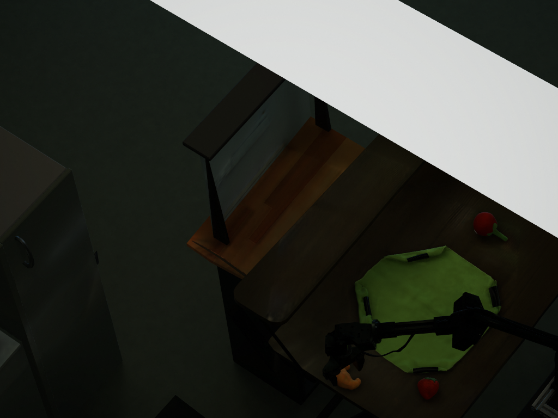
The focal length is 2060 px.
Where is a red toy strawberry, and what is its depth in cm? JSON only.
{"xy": [432, 383], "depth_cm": 429.0}
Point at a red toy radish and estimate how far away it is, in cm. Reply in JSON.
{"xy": [489, 226], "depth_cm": 448.3}
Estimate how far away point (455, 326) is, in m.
4.095
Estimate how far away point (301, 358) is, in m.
4.384
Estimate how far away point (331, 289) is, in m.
4.472
